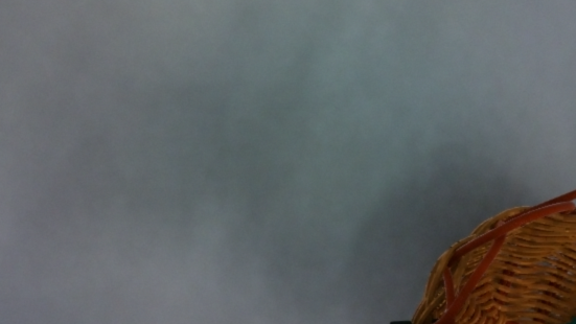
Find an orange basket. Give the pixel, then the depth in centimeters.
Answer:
[473,315], 21.4 centimeters

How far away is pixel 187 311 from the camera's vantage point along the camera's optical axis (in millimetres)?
218

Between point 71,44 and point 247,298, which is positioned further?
point 247,298

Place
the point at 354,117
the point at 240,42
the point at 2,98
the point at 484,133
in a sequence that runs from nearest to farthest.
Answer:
the point at 2,98 → the point at 240,42 → the point at 354,117 → the point at 484,133

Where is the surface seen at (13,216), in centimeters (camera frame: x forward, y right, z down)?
(19.2, -9.2, 1.8)

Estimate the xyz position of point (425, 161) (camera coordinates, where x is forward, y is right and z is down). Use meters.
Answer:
(0.255, 0.062, 0.000)

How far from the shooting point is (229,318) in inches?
8.85

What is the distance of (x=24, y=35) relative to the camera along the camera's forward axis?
188mm

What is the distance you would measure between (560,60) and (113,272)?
0.754 ft

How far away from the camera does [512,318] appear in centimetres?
22.0

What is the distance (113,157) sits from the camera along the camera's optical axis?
7.98 inches

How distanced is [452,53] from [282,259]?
0.12 meters

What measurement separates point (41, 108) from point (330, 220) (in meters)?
0.12

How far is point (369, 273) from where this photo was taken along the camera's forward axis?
0.25 metres

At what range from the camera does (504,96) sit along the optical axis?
269 mm

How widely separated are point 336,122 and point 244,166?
0.04m

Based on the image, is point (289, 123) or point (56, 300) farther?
point (289, 123)

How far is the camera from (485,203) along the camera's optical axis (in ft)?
0.89
